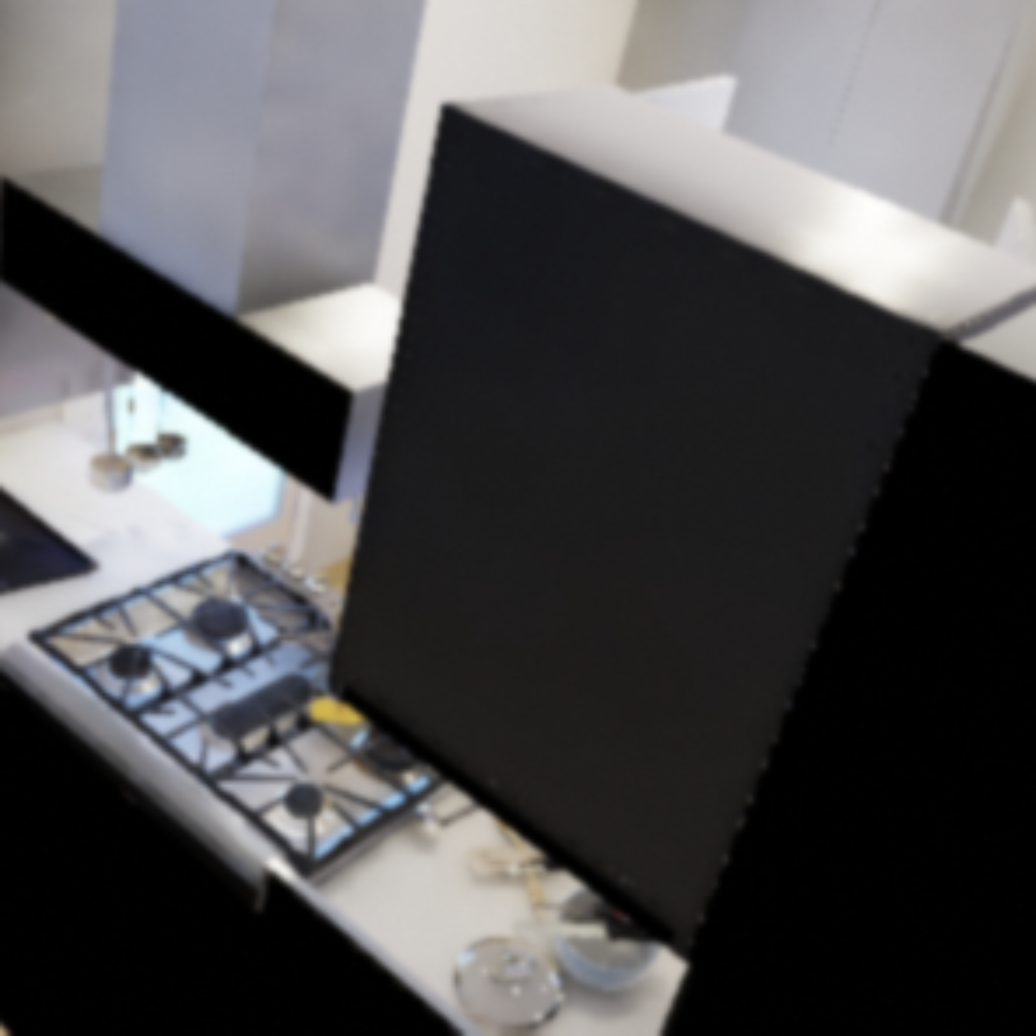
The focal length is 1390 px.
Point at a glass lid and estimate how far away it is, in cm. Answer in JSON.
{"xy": [491, 971], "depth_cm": 222.3}
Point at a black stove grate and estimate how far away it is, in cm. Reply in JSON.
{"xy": [306, 862], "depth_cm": 229.9}
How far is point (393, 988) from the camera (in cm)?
208.0
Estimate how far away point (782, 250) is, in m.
1.384
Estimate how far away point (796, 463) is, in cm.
141.2
